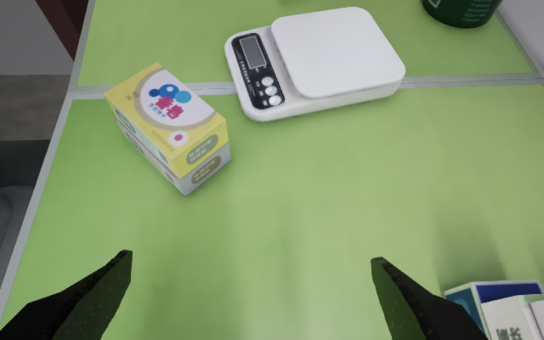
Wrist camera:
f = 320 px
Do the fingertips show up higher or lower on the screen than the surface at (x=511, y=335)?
Higher.

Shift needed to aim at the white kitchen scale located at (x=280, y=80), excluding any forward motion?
Right by 16 mm, up by 50 mm.

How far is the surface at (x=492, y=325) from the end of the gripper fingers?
199 mm.

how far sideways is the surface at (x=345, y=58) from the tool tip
Right by 92 mm.

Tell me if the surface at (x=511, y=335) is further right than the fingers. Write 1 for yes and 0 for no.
1

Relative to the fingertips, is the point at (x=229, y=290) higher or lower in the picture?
Lower.

